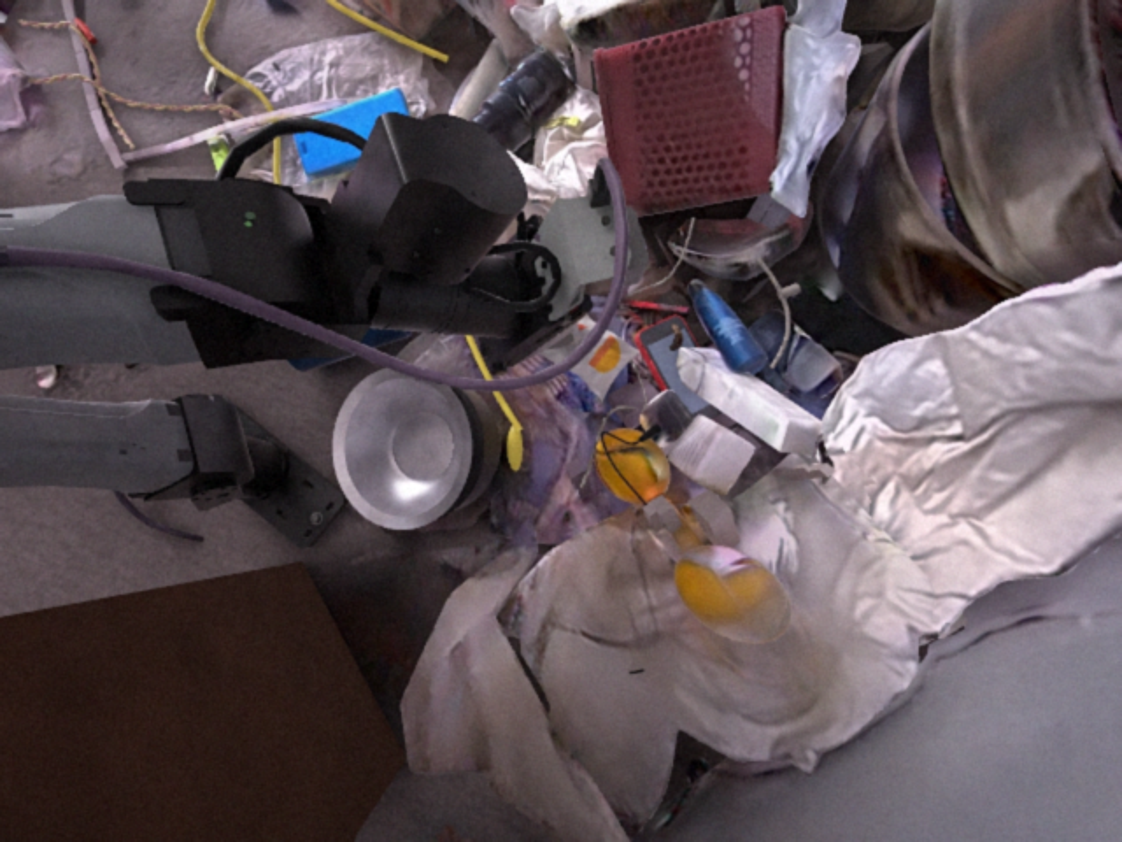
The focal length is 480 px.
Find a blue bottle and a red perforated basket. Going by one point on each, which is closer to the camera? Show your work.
Blue bottle: pixel (726, 342), depth: about 46.6 cm
Red perforated basket: pixel (700, 90), depth: about 42.2 cm
Depths: 42.2 < 46.6
Closer to the camera: red perforated basket
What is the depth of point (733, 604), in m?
0.353
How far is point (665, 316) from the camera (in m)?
0.510
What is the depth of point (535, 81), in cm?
54.1
